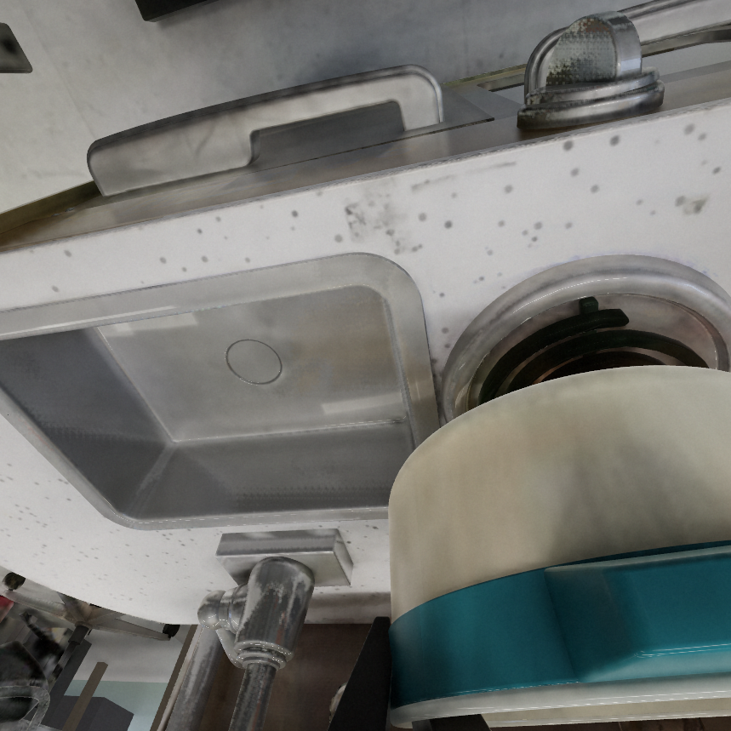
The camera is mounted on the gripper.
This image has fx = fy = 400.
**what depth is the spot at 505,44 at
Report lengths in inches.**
21.7 in

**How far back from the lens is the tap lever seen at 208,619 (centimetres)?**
27.9 cm

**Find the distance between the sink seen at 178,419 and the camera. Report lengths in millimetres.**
332 mm

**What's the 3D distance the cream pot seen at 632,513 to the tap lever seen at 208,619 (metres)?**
0.301 m

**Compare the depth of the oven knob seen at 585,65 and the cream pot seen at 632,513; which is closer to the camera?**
the cream pot

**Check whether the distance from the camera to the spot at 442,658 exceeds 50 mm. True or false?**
true

